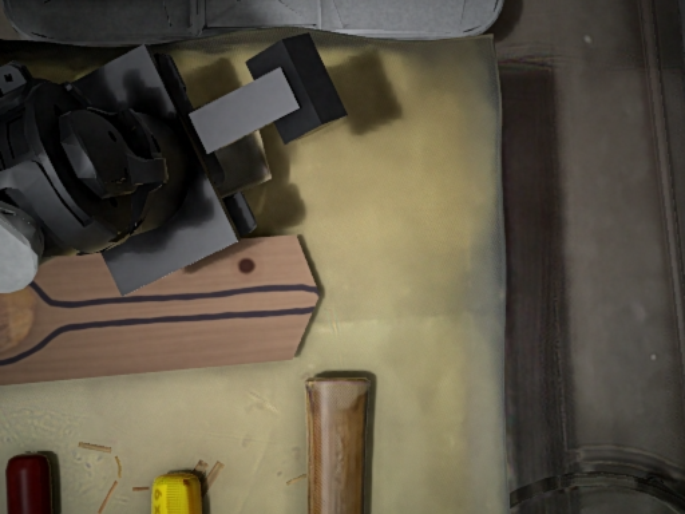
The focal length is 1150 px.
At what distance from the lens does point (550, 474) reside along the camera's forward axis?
4.693 feet

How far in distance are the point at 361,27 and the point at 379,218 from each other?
19.76 inches

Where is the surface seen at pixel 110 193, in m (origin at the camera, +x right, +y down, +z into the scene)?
(-0.085, -0.023, 0.422)

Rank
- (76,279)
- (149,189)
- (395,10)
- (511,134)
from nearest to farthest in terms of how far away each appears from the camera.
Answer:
(149,189), (76,279), (395,10), (511,134)

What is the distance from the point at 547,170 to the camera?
4.703 feet

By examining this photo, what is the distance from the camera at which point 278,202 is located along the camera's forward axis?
2.261ft

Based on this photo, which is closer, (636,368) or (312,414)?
(312,414)

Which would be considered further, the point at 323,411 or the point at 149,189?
the point at 323,411

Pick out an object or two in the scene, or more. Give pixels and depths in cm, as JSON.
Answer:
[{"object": "red handled screwdriver", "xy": [22, 493], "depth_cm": 64.4}]

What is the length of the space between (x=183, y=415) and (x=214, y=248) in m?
0.169

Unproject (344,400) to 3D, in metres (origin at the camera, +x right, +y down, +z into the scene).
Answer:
(0.001, 0.082, 0.662)

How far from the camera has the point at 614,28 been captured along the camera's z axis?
4.761 ft

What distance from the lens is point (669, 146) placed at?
4.752ft

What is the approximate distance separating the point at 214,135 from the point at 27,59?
207 mm

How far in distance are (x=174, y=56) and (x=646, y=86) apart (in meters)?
0.909

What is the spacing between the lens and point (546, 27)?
1440mm

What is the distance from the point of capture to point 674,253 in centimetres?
144.3

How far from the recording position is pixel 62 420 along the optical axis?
672 mm
